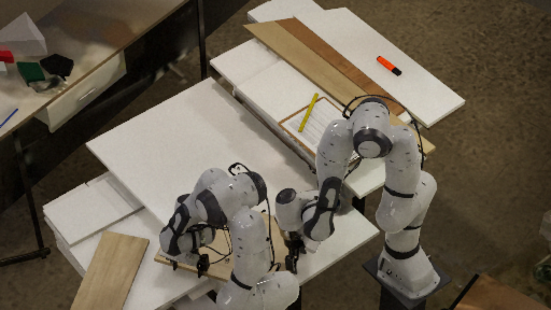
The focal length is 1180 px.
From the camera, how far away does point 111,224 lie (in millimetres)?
4255

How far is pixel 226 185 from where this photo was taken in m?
3.398

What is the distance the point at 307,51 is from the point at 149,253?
1008mm

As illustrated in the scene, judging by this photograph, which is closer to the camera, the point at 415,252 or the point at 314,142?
the point at 415,252

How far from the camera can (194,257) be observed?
12.597 feet

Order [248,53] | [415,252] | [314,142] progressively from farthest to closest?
[248,53] > [314,142] > [415,252]

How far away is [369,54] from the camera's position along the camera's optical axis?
4.532m

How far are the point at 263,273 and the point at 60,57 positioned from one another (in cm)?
170.3

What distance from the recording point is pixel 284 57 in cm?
451.6

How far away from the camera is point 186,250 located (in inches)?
147.55

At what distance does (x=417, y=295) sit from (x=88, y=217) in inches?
47.86

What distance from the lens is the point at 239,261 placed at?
134.81 inches

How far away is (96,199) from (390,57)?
123.6 centimetres

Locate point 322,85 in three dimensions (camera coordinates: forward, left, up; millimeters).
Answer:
(4413, -175, 260)

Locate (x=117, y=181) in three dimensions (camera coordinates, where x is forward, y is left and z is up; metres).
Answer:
(4.383, 0.586, -0.098)

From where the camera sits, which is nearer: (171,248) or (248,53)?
(171,248)

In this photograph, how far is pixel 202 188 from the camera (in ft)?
11.431
